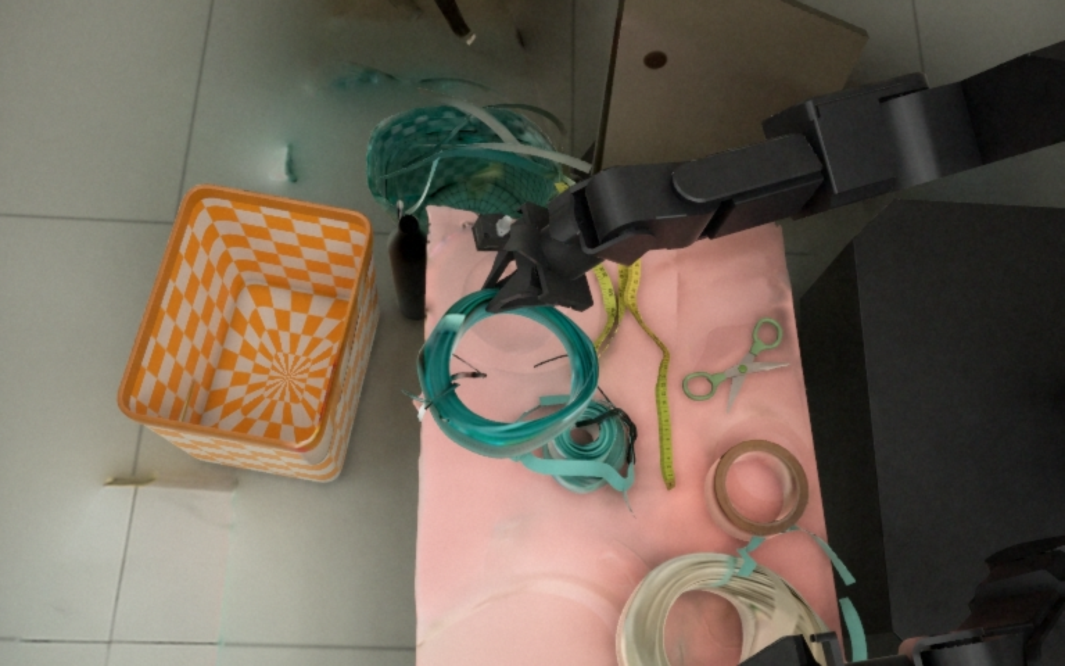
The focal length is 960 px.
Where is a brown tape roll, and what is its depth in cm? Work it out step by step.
Position in the image: (789, 482)
Endpoints: (710, 513), (802, 466)
Size in pixels = sqrt((802 - 710)^2 + (513 - 466)^2) = 103 px
Physical size ≈ 11.0 cm
Depth = focal length * physical size / size in pixels = 960 * 11.0 / 103 = 102.5 cm
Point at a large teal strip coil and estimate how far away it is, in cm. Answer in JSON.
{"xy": [492, 446], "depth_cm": 88.4}
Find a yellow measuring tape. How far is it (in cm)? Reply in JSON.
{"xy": [633, 283], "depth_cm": 112.2}
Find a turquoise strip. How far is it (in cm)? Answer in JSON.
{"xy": [570, 466], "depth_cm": 98.2}
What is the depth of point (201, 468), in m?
1.32
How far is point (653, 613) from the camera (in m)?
0.94
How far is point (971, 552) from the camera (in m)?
1.10
